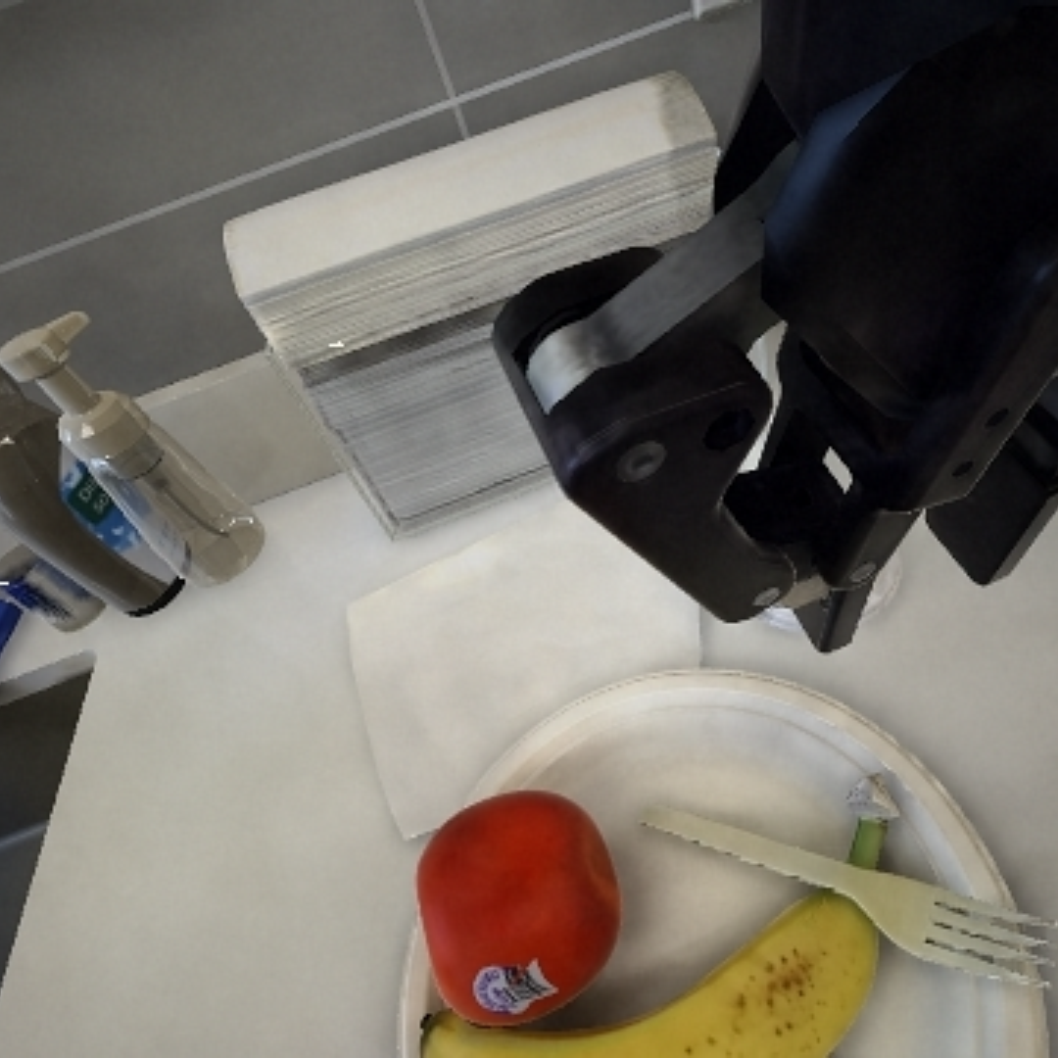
I'd like the distance from the camera to the clear soap dispenser. [inches] -> ~16.9 inches
How wide must the gripper open to fit around the red apple near <480, 877> in inches? -> ~2.7 inches
What is the distance between the clear soap dispenser near <160, 471> and the beige plastic fork near <912, 906>, measured point to point in inches? -> ~17.8 inches
If I'm looking through this camera, how far away is the red apple near <480, 877> in inches? -> ~9.3 inches
Depth to the dish soap bottle, please. [inches] -> ~15.4 inches
